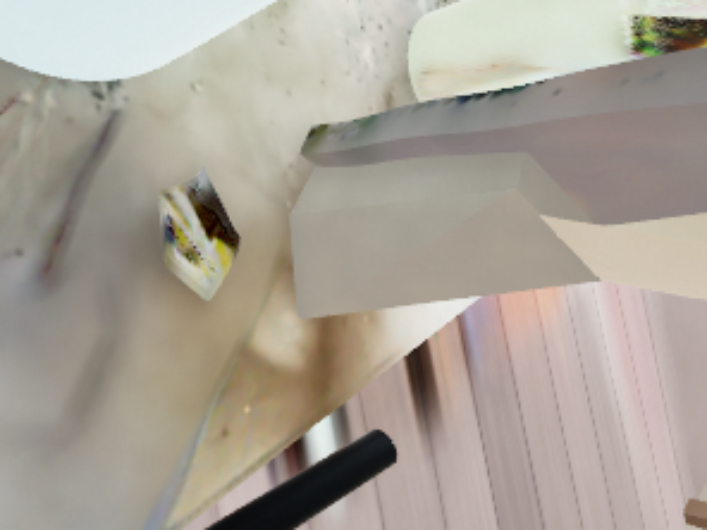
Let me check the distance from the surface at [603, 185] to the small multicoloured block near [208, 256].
Roughly 6.1 inches
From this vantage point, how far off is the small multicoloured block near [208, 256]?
Roughly 10.6 inches
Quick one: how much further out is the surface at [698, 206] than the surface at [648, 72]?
Roughly 1.7 inches
